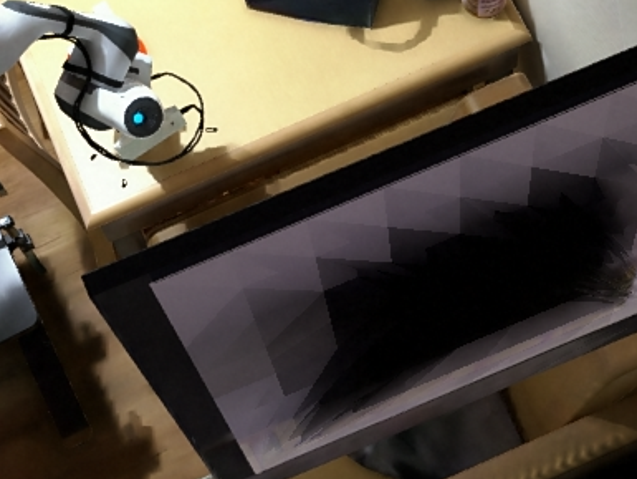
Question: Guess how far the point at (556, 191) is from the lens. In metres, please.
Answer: 1.39

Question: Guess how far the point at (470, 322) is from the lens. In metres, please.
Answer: 1.64

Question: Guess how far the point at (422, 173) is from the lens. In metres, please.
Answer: 1.23

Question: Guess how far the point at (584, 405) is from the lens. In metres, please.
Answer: 2.57

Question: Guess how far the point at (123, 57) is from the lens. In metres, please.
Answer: 2.41

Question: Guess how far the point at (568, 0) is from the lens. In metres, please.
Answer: 2.53

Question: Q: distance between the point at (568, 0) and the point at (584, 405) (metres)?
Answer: 0.69

